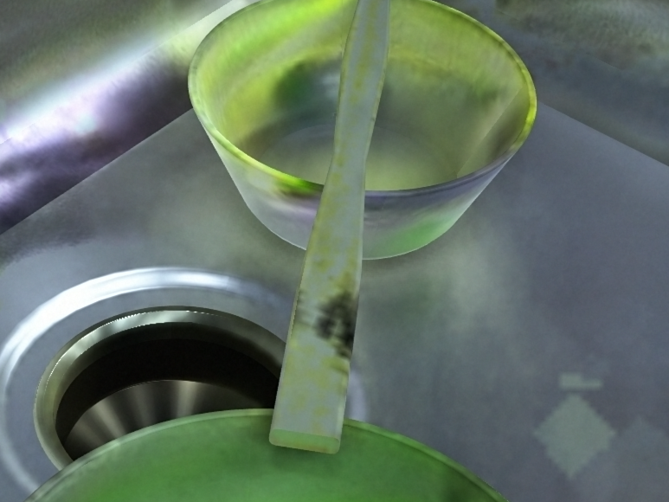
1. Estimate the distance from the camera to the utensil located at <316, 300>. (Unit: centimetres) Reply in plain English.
It's roughly 49.6 cm from the lens.
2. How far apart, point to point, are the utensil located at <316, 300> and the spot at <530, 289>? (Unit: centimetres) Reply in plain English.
roughly 15.7 cm
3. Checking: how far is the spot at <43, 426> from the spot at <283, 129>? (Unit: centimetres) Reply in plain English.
15.3 cm
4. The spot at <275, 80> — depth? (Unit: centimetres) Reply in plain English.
About 67.0 cm from the camera.
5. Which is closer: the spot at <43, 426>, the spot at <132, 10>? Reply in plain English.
The nearer one is the spot at <43, 426>.
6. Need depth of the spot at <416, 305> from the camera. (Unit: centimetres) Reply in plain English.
The spot at <416, 305> sits about 62.8 cm away.
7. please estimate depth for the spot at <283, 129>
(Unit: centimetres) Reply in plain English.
About 67.5 cm from the camera.
